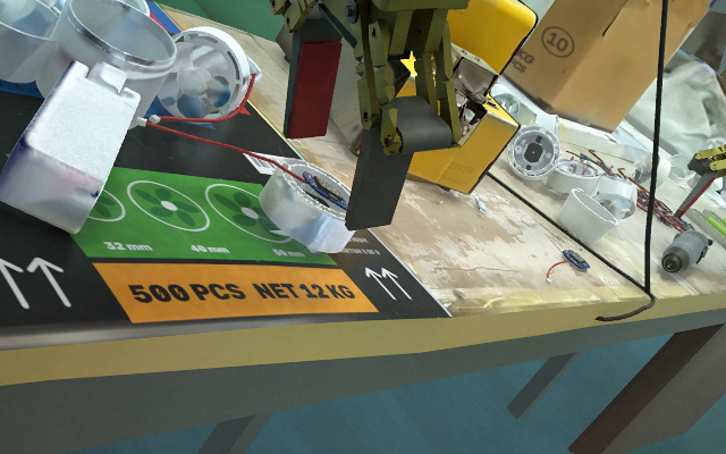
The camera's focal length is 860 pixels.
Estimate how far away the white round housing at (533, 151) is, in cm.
87.5
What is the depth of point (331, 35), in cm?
43.0
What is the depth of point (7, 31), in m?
0.39
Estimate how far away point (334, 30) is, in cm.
42.8
